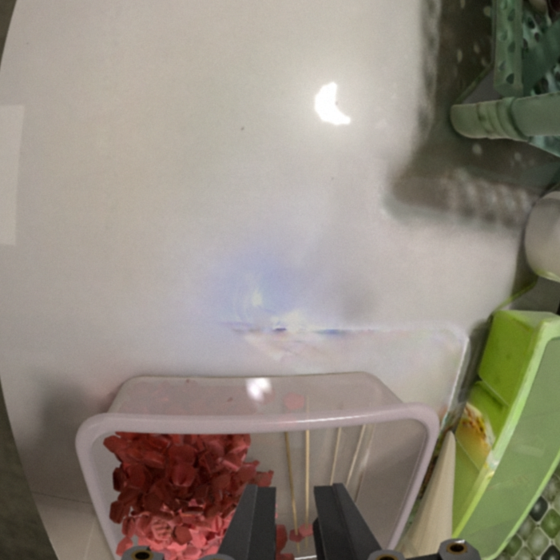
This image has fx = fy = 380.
Question: What's the camera depth reading for the surface at column 14, row 459, in m?
Answer: Approximately 1.074 m

Question: Find the depth of the surface at column 494, row 459. (Unit: m)
Answer: Approximately 0.245 m

Question: checking depth order, the surface at column 244, row 508 or the surface at column 482, row 456 nearer the camera?
Answer: The surface at column 244, row 508

Question: Which one is less deep in the scene, the surface at column 379, row 554 or the surface at column 512, row 16?
Answer: The surface at column 379, row 554

Question: What distance separates the surface at column 519, row 91 from the camera, in m?
Answer: Approximately 0.175 m

Question: Judging from the image, how far is the surface at column 14, row 459 from the surface at column 482, row 456, in m?
Answer: Approximately 1.526 m

Question: Give an estimate of the distance between the surface at column 519, row 91 and the surface at column 494, row 459. (Unit: m)
Answer: Approximately 0.269 m

Question: Please estimate how far the surface at column 244, row 508 lies from the surface at column 512, row 16. (Unit: m)
Answer: Approximately 0.340 m

